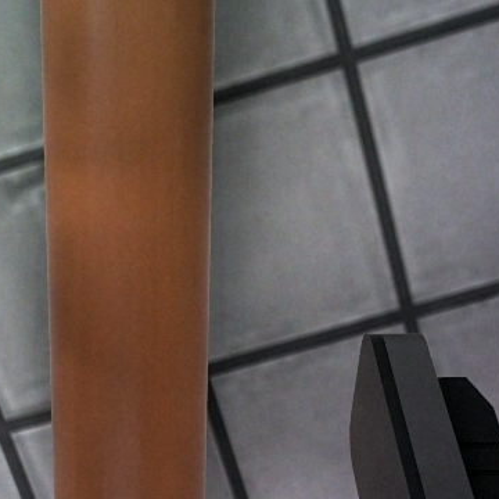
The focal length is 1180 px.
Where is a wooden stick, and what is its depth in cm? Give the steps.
Pixel: (147, 187)
Edge pixels: (45, 199), (210, 199)
Apparent size = 210 − 45 = 165 px
Actual size ≈ 2.5 cm
Depth = focal length × actual size / apparent size = 1180 × 2.5 / 165 = 17.9 cm
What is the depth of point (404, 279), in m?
0.204
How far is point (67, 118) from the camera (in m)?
0.170
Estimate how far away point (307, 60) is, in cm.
19.2
